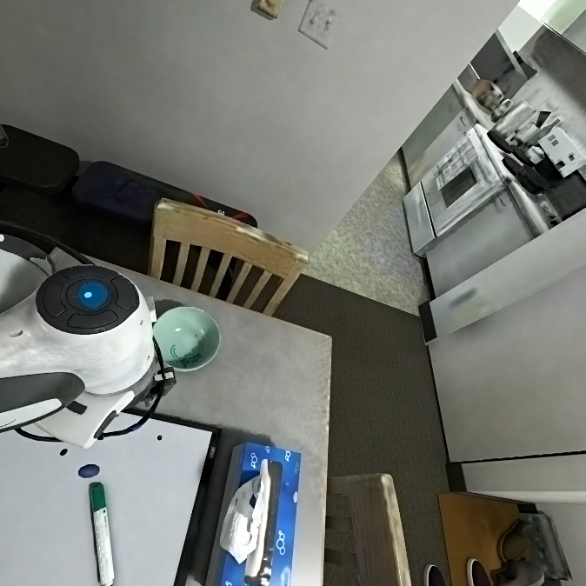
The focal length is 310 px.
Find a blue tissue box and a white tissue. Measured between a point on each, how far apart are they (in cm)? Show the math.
Blue tissue box: pixel (263, 565), depth: about 51.7 cm
White tissue: pixel (236, 525), depth: about 52.2 cm
Offset in the image plane: about 7.8 cm
Depth offset = 52.2 - 51.7 = 0.5 cm
Straight-line distance = sqrt(offset in the image plane^2 + depth offset^2) = sqrt(7.8^2 + 0.5^2) = 7.8 cm
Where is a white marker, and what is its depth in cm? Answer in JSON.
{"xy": [104, 539], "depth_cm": 49.8}
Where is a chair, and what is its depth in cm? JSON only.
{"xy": [276, 250], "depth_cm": 86.9}
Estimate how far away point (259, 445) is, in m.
0.611
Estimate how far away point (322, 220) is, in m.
1.693
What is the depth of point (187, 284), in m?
1.676
